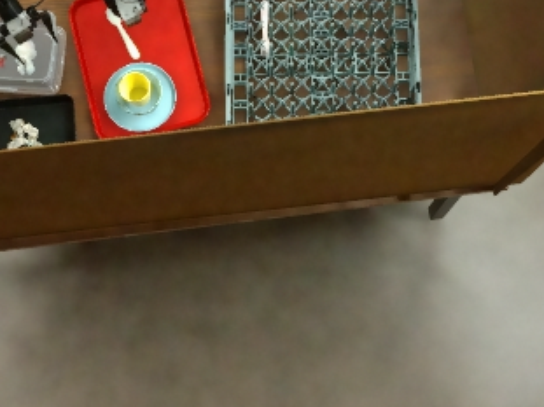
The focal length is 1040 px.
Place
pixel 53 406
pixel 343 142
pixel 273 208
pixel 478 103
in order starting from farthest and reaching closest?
pixel 53 406, pixel 273 208, pixel 343 142, pixel 478 103

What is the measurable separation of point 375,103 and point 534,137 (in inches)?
20.78

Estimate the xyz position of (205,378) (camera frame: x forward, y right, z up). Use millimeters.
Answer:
(3339, -212, -559)

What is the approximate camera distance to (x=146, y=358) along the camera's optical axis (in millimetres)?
3353

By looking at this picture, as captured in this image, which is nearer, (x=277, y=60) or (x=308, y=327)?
(x=277, y=60)

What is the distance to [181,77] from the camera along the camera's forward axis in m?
2.73

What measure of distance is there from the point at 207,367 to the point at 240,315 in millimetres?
198

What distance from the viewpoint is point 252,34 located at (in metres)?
2.71

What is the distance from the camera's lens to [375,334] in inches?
132.30

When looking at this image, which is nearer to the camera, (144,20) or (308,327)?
(144,20)

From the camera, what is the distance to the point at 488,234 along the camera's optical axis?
342.0 cm

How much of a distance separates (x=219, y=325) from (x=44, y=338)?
56.1 centimetres

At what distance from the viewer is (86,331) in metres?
3.37

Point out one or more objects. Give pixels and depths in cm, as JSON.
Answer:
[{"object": "clear plastic container", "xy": [62, 37], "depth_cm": 275.9}, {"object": "red tray", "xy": [179, 60], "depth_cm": 274.0}]

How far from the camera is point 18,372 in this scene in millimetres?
3349

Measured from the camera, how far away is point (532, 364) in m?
3.34

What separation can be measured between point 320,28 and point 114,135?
61.1 centimetres

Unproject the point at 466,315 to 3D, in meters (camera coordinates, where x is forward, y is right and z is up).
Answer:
(3.369, 0.632, -0.364)
